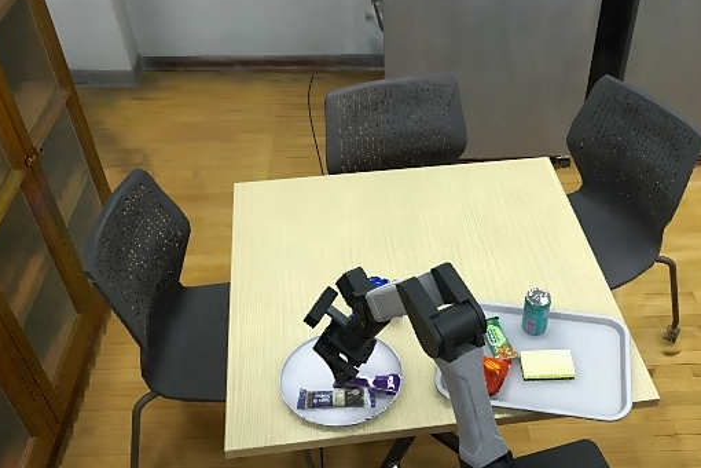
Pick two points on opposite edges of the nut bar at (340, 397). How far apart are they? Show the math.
Physical span ≈ 16.0 cm
Opposite edges: (298, 399), (374, 397)
Apparent span = √((374 - 298)² + (399 - 397)²) = 76 px
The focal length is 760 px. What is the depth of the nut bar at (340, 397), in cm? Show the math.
Depth = focal length · physical span / apparent span = 760 · 16.0 / 76 = 160.0 cm
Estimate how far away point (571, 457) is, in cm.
143.7
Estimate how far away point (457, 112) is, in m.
2.38
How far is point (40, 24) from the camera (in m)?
2.21
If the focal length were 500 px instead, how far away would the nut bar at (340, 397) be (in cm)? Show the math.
Depth = focal length · physical span / apparent span = 500 · 16.0 / 76 = 105.3 cm
